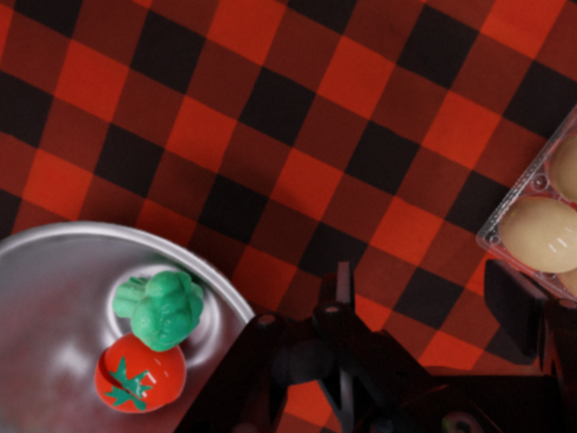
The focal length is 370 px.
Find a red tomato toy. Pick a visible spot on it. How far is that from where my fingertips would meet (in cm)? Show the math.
Where the fingertips would meet: at (416, 277), depth ≈ 16.5 cm
Red tomato toy: at (140, 373), depth ≈ 24.6 cm
Forward = object depth - fingertip depth = 24.6 - 16.5 = 8.1 cm
Right of the fingertips ≈ -16.7 cm
Down from the fingertips ≈ 8.4 cm
Total distance = sqrt(forward^2 + right^2 + down^2) = sqrt(8.1^2 + (-16.7)^2 + 8.4^2) = 20.4 cm
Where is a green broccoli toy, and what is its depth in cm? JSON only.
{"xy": [166, 312], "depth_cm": 23.5}
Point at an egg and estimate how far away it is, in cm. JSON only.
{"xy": [572, 162], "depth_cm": 20.8}
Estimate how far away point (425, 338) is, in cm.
28.6
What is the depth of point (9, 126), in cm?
25.6
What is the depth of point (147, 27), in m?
0.240
